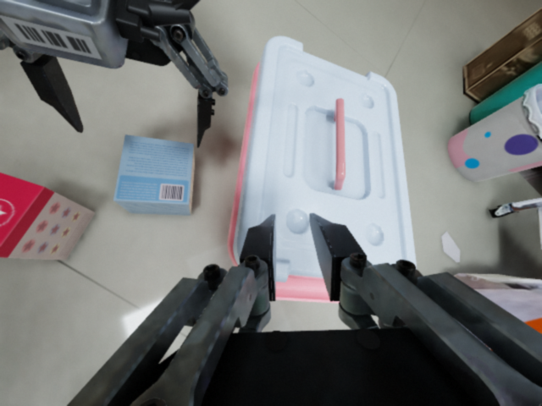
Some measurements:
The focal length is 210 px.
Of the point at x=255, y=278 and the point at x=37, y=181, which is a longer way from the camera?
The point at x=37, y=181
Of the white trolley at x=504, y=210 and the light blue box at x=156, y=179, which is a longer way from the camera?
The white trolley
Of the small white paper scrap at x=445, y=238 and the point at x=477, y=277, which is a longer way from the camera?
The small white paper scrap at x=445, y=238
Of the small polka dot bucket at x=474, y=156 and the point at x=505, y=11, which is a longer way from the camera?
The point at x=505, y=11
